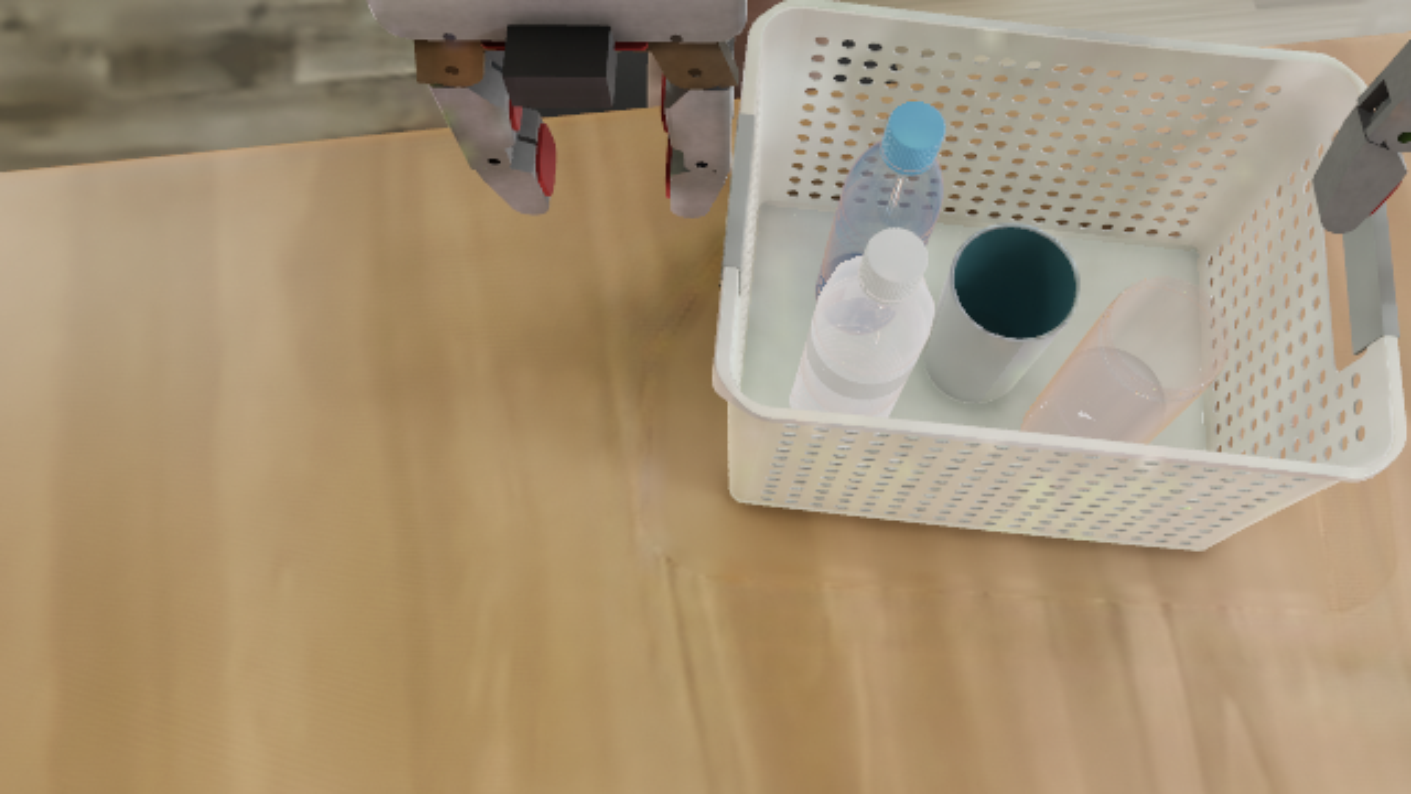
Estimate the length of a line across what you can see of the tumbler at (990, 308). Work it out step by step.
True size: about 7.6 cm
Edges: (948, 273), (1042, 351)
Size in pixels = sqrt((1042 - 948)^2 + (351 - 273)^2) = 122 px
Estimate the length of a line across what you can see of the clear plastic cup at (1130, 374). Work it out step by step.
True size: about 6.8 cm
Edges: (1082, 337), (1181, 414)
Size in pixels = sqrt((1181 - 1082)^2 + (414 - 337)^2) = 125 px
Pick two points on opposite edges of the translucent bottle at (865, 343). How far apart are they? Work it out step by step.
True size: about 6.4 cm
Edges: (809, 327), (917, 359)
Size in pixels = sqrt((917 - 809)^2 + (359 - 327)^2) = 113 px
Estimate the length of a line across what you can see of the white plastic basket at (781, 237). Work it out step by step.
True size: about 35.9 cm
Edges: (723, 245), (1397, 317)
Size in pixels = sqrt((1397 - 723)^2 + (317 - 245)^2) = 678 px
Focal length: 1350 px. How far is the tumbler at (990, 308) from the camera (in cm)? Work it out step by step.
Distance from the camera = focal length * true size / size in pixels = 1350 * 7.6 / 122 = 84.1 cm
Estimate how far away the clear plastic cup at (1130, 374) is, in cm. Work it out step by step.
Distance from the camera = focal length * true size / size in pixels = 1350 * 6.8 / 125 = 73.4 cm
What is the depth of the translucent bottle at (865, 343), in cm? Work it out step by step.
Distance from the camera = focal length * true size / size in pixels = 1350 * 6.4 / 113 = 76.5 cm
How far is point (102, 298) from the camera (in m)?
0.907
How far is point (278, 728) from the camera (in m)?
0.812
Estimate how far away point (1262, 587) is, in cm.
87.0
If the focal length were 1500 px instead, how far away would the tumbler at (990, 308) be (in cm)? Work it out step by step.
Distance from the camera = focal length * true size / size in pixels = 1500 * 7.6 / 122 = 93.4 cm
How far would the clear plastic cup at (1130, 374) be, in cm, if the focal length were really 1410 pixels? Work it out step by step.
Distance from the camera = focal length * true size / size in pixels = 1410 * 6.8 / 125 = 76.7 cm
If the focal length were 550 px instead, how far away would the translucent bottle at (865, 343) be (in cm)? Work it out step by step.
Distance from the camera = focal length * true size / size in pixels = 550 * 6.4 / 113 = 31.2 cm
